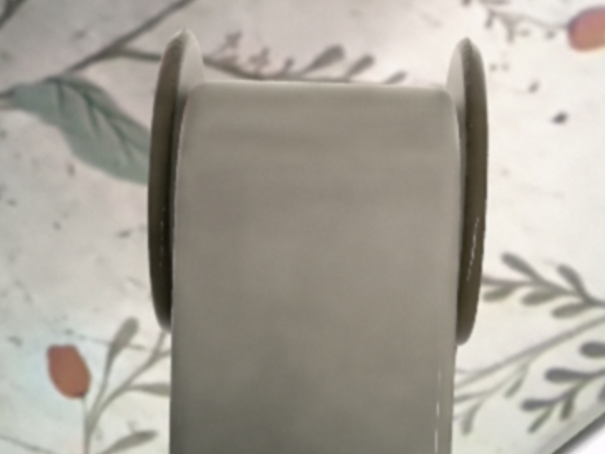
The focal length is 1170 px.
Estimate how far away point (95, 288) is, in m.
0.195
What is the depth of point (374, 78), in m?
0.180
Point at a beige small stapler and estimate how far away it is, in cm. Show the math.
Pixel: (341, 253)
Edges: (151, 299), (477, 308)
Size in the image = √((477 - 151)² + (308 - 299)²) = 326 px
True size ≈ 2.6 cm
Distance = focal length × true size / size in the image = 1170 × 2.6 / 326 = 9.3 cm
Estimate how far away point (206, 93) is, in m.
0.091
